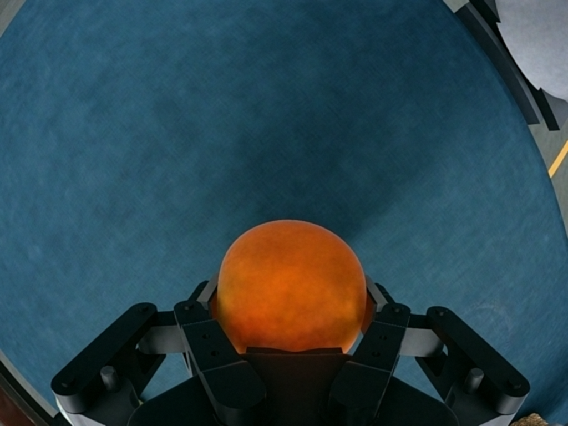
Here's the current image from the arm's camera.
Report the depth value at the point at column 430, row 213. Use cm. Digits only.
20
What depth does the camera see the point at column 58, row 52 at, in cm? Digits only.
17
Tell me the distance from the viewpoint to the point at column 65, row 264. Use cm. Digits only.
20
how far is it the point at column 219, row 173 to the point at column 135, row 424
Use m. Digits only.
0.16
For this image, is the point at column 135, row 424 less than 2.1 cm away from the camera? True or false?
False
